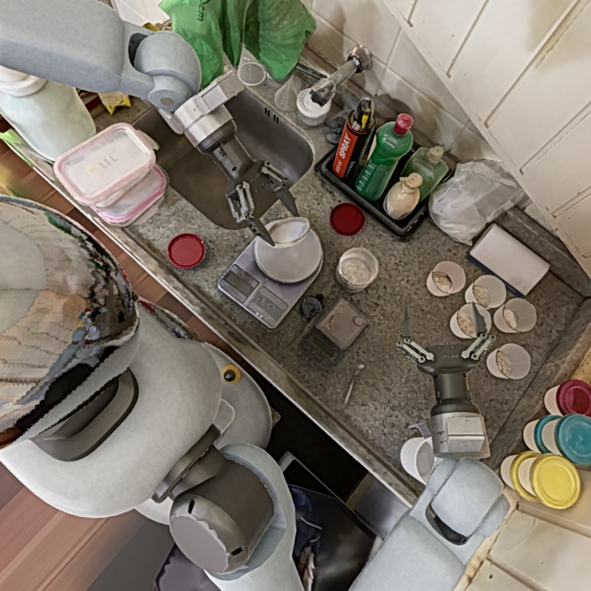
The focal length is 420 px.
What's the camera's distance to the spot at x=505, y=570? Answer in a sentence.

Along the camera's viewing axis, the spot at x=505, y=570 is 679 mm out.

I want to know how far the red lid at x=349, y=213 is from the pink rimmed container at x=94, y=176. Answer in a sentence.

In the real scene, the red lid at x=349, y=213 and the pink rimmed container at x=94, y=176 are separated by 537 mm, point to point.

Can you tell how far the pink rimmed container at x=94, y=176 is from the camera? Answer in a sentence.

The pink rimmed container at x=94, y=176 has a depth from the camera of 795 mm.

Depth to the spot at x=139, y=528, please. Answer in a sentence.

The z-distance from the camera to the spot at x=139, y=528 is 1543 mm.

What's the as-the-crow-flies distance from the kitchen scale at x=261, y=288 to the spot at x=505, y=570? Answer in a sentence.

As the crow flies, the kitchen scale at x=261, y=288 to the spot at x=505, y=570 is 654 mm.

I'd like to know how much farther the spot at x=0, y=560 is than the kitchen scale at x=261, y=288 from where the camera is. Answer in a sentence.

Seen from the camera, the spot at x=0, y=560 lies further off than the kitchen scale at x=261, y=288 by about 592 mm.

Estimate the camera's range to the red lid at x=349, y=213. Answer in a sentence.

From the lens, the red lid at x=349, y=213 is about 970 mm away.

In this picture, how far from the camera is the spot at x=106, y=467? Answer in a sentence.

Measured from the camera, the spot at x=106, y=467 is 409 mm away.

